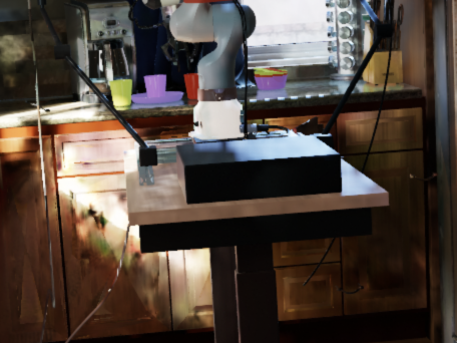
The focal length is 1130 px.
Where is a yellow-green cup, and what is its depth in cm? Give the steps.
Pixel: (124, 89)
Opposite edges: (120, 79), (120, 106)
Span in pixels = 106 − 79 = 27 px
Physical span ≈ 9.0 cm
Depth = focal length × physical span / span in pixels = 1130 × 9.0 / 27 = 376.7 cm
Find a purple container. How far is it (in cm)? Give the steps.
Pixel: (277, 84)
Opposite edges: (256, 84), (285, 81)
Span in pixels = √((285 − 256)² + (84 − 81)²) = 29 px
Physical span ≈ 10.4 cm
Depth = focal length × physical span / span in pixels = 1130 × 10.4 / 29 = 405.2 cm
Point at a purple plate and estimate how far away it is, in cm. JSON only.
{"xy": [173, 97], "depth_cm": 381.8}
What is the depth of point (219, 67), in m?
3.331
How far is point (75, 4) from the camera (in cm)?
400.4
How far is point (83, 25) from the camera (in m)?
3.912
